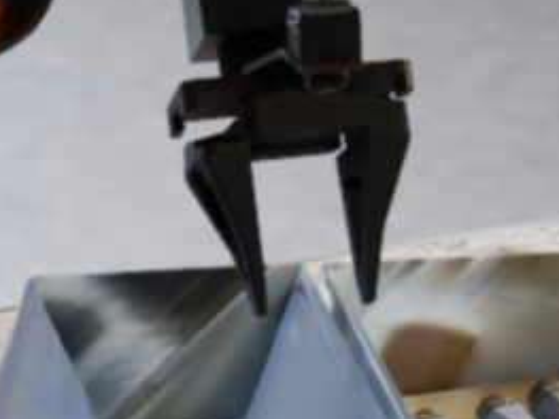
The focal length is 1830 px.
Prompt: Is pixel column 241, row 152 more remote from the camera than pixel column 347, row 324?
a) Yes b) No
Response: b

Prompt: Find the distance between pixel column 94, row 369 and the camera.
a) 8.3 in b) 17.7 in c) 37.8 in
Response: c

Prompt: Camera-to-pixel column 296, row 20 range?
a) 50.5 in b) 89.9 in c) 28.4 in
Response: c

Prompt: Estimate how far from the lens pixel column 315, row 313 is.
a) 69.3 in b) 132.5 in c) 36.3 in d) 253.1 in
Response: c

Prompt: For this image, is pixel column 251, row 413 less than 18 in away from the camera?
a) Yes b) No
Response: b

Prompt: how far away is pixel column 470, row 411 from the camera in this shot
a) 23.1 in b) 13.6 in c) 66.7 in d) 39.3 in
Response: d

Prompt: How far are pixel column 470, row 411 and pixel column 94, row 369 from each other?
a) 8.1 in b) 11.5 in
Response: a

